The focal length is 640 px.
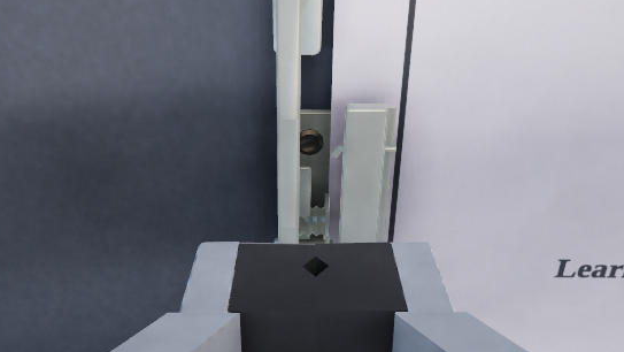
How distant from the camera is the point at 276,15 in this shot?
0.128m

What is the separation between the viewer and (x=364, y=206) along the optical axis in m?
0.152

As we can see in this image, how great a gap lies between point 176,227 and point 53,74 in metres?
0.051

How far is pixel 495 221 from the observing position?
17.2cm

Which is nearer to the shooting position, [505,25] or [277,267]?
[277,267]

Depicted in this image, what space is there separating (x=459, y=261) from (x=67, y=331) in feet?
0.378

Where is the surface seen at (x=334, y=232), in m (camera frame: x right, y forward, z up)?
(0.006, 0.173, -0.015)

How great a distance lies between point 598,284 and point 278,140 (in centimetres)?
10.4

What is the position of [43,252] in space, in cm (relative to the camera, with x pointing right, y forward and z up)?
(-7.3, 17.2, -2.1)

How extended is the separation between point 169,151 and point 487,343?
11.5 centimetres

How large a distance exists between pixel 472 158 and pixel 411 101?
0.075ft

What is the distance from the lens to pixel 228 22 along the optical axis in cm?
14.6

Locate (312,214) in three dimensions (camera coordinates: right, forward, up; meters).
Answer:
(0.000, 0.165, -0.010)

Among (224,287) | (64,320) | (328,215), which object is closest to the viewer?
(224,287)

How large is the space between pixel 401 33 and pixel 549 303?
0.308 feet

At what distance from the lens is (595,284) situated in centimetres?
18.4

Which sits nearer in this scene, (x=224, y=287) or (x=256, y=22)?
(x=224, y=287)

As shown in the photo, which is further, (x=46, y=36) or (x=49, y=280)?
(x=49, y=280)

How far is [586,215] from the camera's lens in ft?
0.563

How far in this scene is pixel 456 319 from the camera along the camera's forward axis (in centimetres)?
6.5

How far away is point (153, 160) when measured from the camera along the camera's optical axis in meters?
0.162

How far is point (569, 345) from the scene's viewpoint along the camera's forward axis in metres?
0.196

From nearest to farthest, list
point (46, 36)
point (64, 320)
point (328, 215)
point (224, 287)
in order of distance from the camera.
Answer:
point (224, 287) < point (46, 36) < point (328, 215) < point (64, 320)
